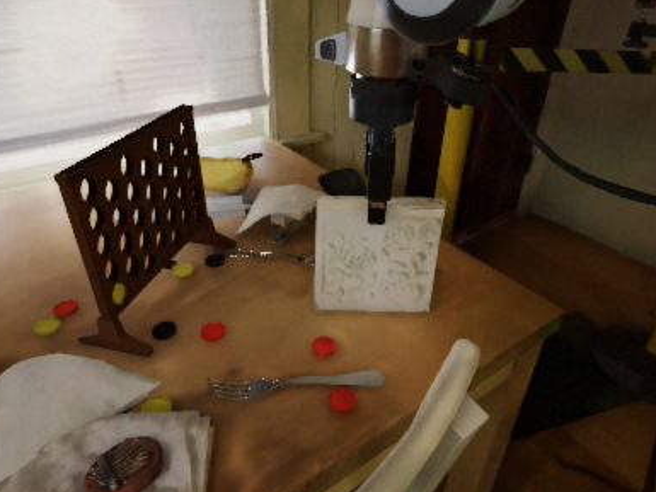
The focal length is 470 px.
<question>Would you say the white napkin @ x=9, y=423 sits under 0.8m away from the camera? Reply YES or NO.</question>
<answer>YES</answer>
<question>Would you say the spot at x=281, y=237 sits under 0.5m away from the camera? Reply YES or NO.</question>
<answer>NO</answer>
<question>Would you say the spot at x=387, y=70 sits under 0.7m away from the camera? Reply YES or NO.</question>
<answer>YES</answer>
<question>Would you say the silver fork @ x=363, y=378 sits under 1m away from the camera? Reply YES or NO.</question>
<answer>YES</answer>
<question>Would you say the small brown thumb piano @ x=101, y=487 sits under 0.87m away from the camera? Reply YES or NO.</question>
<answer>YES</answer>
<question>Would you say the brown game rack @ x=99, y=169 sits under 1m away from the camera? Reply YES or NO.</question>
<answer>YES</answer>
